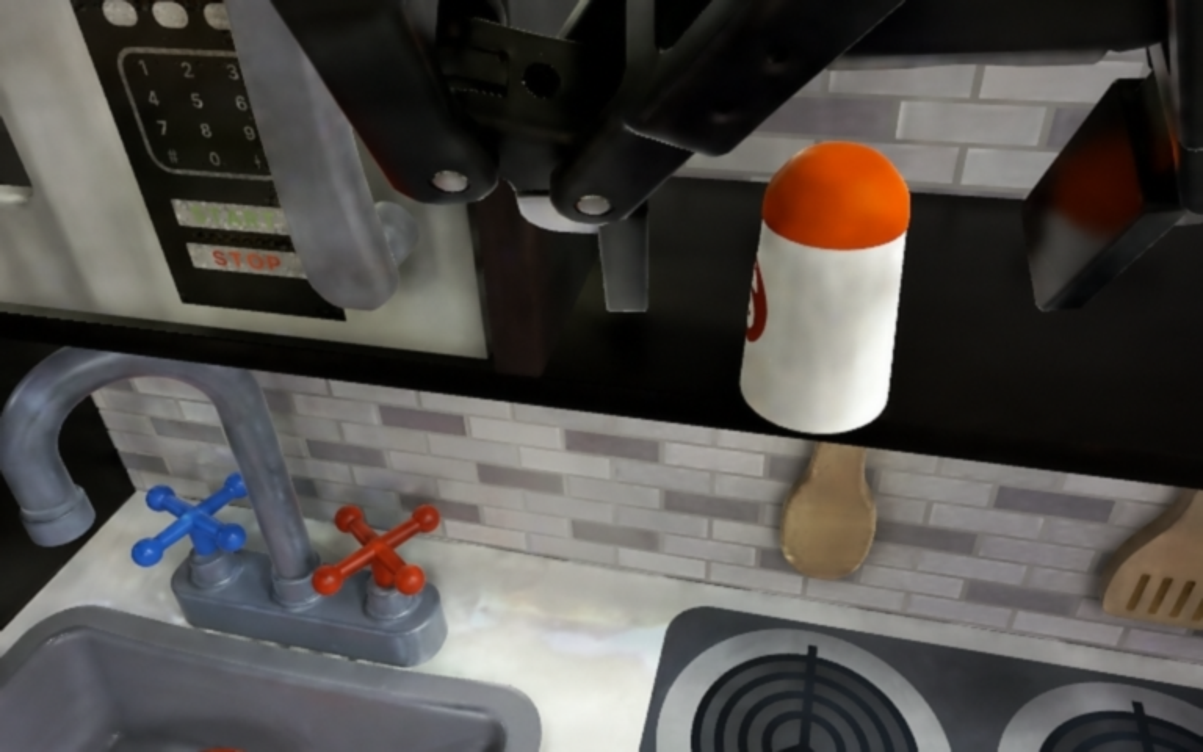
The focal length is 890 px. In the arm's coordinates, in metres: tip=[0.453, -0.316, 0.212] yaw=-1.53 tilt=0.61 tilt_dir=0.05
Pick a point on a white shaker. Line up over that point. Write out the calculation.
White shaker: pixel (810, 293)
Going straight down, the gripper lands: below the image
Offset right in the image ≈ -0.002 m
Offset up in the image ≈ 0.005 m
Image right, in the arm's axes = (cos(yaw), sin(yaw)) = (cos(-1.53), sin(-1.53)) = (0.041, -0.999)
Image up, in the arm's axes = (-sin(yaw), cos(yaw)) = (0.999, 0.041)
Move = offset right · image right + offset up · image up = -0.002 · (0.041, -0.999) + 0.005 · (0.999, 0.041) = (0.005, 0.002) m
New position = tip + move = (0.453, -0.316) + (0.005, 0.002) = (0.458, -0.314) m
Length of the move = √(0.005² + 0.002²) = 0.005 m
Already lined up (within 0.02 m)? 0.005 < 0.02, so yes
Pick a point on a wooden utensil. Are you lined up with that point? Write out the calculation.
Wooden utensil: pixel (845, 520)
Going straight down, the gripper lands: below the image
Offset right in the image ≈ 0.048 m
Offset up in the image ≈ 0.120 m
Image right, in the arm's axes = (cos(yaw), sin(yaw)) = (cos(-1.53), sin(-1.53)) = (0.041, -0.999)
Image up, in the arm's axes = (-sin(yaw), cos(yaw)) = (0.999, 0.041)
Move = offset right · image right + offset up · image up = 0.048 · (0.041, -0.999) + 0.120 · (0.999, 0.041) = (0.122, -0.043) m
New position = tip + move = (0.453, -0.316) + (0.122, -0.043) = (0.575, -0.359) m
Length of the move = √(0.122² + (-0.043)²) = 0.129 m
Lined up (within 0.02 m)? 0.129 ≥ 0.02, so no
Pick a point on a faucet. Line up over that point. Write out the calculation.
Faucet: pixel (235, 389)
Going straight down, the gripper lands: below the image
Offset right in the image ≈ -0.188 m
Offset up in the image ≈ 0.113 m
Image right, in the arm's axes = (cos(yaw), sin(yaw)) = (cos(-1.53), sin(-1.53)) = (0.041, -0.999)
Image up, in the arm's axes = (-sin(yaw), cos(yaw)) = (0.999, 0.041)
Move = offset right · image right + offset up · image up = -0.188 · (0.041, -0.999) + 0.113 · (0.999, 0.041) = (0.105, 0.192) m
New position = tip + move = (0.453, -0.316) + (0.105, 0.192) = (0.558, -0.124) m
Length of the move = √(0.105² + 0.192²) = 0.219 m
Already lined up (within 0.02 m)? 0.219 ≥ 0.02, so no
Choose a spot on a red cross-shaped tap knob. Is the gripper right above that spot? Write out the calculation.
Red cross-shaped tap knob: pixel (376, 545)
Going straight down, the gripper lands: below the image
Offset right in the image ≈ -0.149 m
Offset up in the image ≈ 0.109 m
Image right, in the arm's axes = (cos(yaw), sin(yaw)) = (cos(-1.53), sin(-1.53)) = (0.041, -0.999)
Image up, in the arm's axes = (-sin(yaw), cos(yaw)) = (0.999, 0.041)
Move = offset right · image right + offset up · image up = -0.149 · (0.041, -0.999) + 0.109 · (0.999, 0.041) = (0.103, 0.153) m
New position = tip + move = (0.453, -0.316) + (0.103, 0.153) = (0.556, -0.163) m
Length of the move = √(0.103² + 0.153²) = 0.184 m
Lined up (within 0.02 m)? 0.184 ≥ 0.02, so no
